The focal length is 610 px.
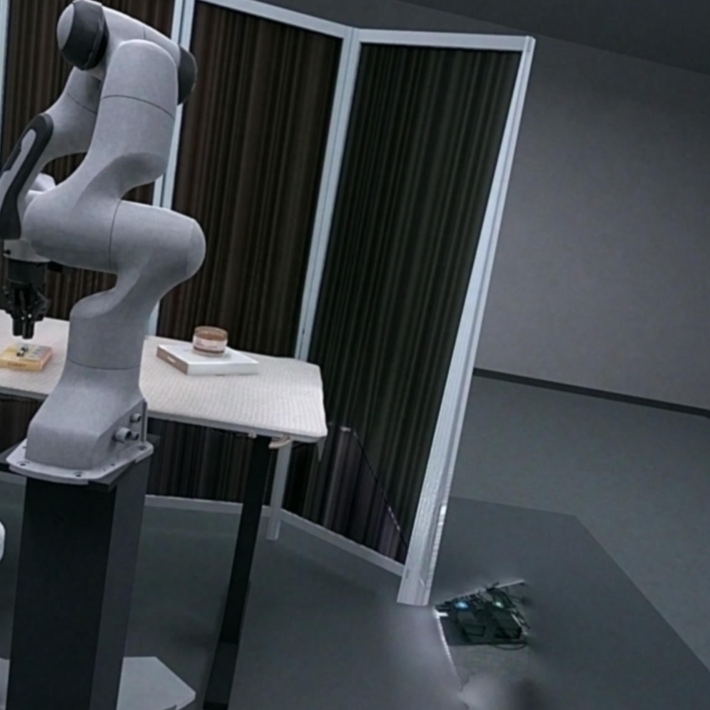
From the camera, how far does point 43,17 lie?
1.810 metres

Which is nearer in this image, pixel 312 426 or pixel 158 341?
pixel 312 426

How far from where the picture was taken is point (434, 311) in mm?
1872

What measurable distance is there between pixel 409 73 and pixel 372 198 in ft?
1.249

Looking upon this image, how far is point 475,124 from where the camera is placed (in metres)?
1.758

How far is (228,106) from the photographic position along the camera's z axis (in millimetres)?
1885

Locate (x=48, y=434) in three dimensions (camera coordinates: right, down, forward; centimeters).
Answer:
(-43.2, 11.3, 86.3)

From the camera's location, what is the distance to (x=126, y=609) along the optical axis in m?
1.113

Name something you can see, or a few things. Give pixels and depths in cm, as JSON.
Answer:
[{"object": "clear glass jar", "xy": [215, 340], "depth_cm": 155.2}, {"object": "white flat box", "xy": [183, 362], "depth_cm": 148.5}]

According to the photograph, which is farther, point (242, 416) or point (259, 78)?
point (259, 78)

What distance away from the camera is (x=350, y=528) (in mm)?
2093

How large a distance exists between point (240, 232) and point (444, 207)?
0.659 m

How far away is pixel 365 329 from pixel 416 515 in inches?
24.38

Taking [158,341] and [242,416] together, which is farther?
[158,341]

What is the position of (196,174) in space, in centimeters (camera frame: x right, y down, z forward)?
(-49.7, -56.5, 191.2)

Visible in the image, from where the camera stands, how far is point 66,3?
5.910 feet

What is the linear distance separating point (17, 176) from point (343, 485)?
137.4cm

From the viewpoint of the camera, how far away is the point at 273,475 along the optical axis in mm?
2197
